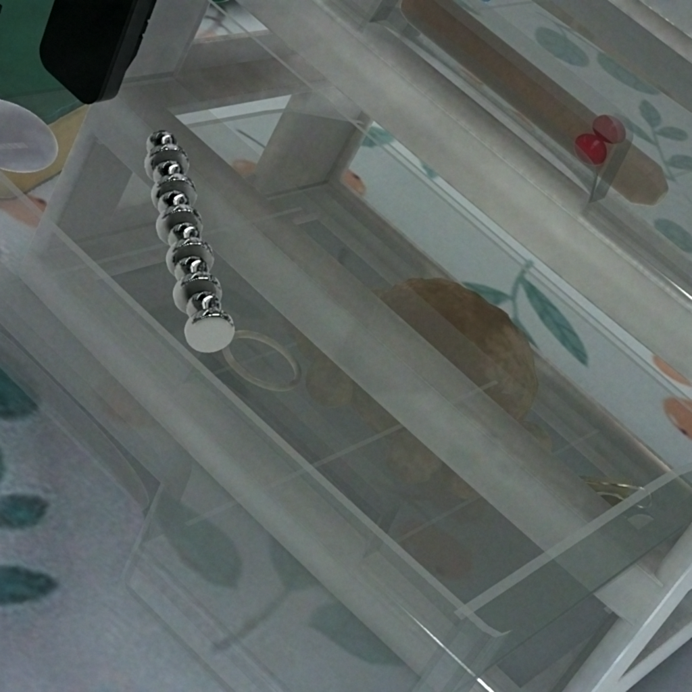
[INFO] estimated depth of the spot at (94, 63): 42 cm
[INFO] depth to the spot at (488, 216): 43 cm
[INFO] the spot at (167, 228) range from camera: 43 cm
[INFO] depth at the spot at (388, 78): 44 cm
[INFO] d(the spot at (458, 109), the spot at (388, 78)): 2 cm
